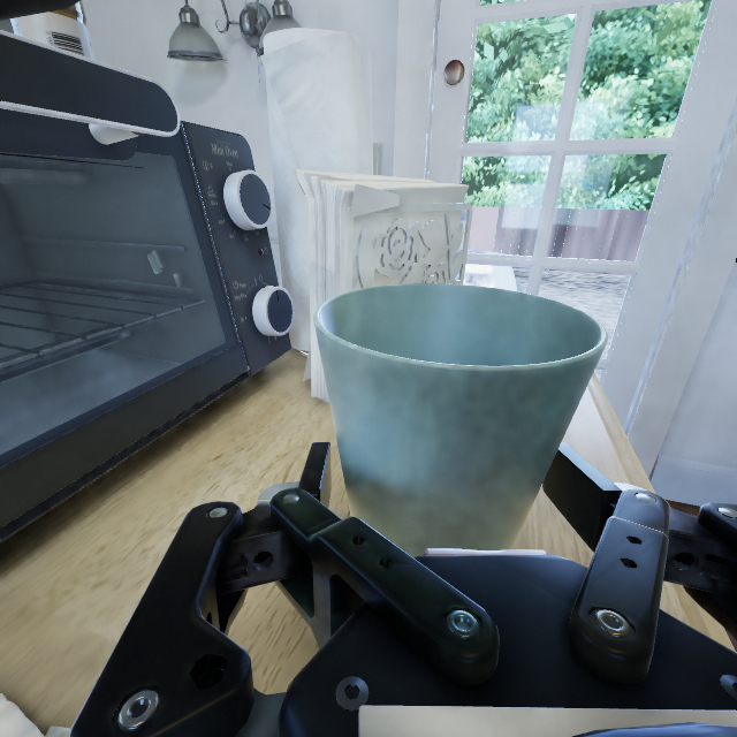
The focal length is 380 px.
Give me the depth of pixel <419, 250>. 31.5 centimetres
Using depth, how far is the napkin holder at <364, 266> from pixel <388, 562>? 22.6 centimetres
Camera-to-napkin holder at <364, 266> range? 27.5 centimetres
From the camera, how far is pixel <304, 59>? 28.5 centimetres
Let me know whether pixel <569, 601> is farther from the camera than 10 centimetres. Nope
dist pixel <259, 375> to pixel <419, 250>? 19.2 centimetres
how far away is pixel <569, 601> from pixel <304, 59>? 35.7 centimetres
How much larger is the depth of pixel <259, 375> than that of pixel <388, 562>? 29.8 centimetres
